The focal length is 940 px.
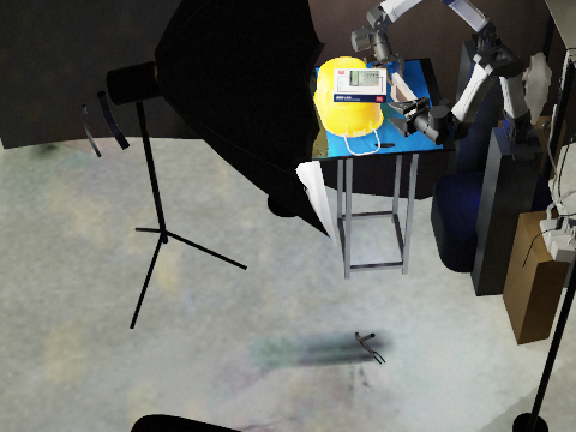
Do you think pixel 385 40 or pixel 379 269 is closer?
pixel 385 40

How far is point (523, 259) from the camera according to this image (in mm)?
3305

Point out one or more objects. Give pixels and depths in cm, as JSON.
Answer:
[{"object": "calculator box", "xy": [365, 89], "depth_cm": 308.7}, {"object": "power strip", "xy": [559, 238], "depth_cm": 311.9}, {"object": "sack", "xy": [539, 66], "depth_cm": 365.3}, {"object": "brown carton", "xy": [528, 317], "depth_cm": 336.7}, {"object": "yellow basin", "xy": [352, 118], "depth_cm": 314.0}]

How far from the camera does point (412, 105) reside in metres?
2.971

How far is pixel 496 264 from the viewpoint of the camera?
138.49 inches

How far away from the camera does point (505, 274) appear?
11.689ft

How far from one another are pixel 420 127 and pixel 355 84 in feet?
0.934

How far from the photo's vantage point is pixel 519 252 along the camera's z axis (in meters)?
3.358

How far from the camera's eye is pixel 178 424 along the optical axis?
203.0 centimetres

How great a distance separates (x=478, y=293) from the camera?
363.7 centimetres

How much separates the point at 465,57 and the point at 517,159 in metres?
0.618

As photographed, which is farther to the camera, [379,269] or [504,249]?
[379,269]

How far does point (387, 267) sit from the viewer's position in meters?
3.696

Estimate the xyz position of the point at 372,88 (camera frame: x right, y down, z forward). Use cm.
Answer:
(27.8, -42.0, 309.0)

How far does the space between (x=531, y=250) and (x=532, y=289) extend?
14.5cm

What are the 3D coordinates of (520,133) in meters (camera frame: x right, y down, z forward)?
(0.766, -0.271, 3.102)

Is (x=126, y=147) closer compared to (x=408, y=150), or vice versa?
(x=408, y=150)

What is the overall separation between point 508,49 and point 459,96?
836 mm
